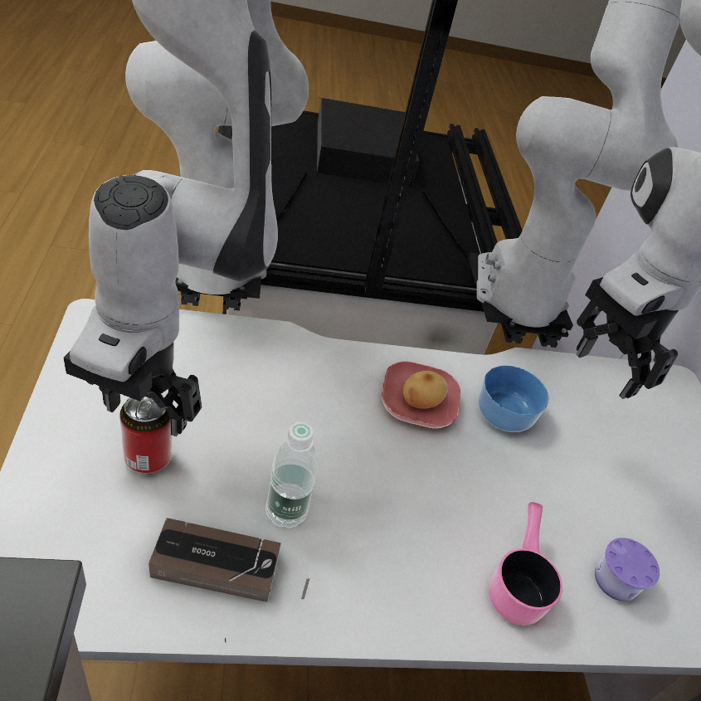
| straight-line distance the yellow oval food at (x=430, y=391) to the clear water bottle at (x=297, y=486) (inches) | 12.9 |
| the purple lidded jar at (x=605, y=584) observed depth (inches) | 36.0 |
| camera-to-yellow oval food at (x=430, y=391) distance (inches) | 42.5 |
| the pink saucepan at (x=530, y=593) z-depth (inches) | 35.4 |
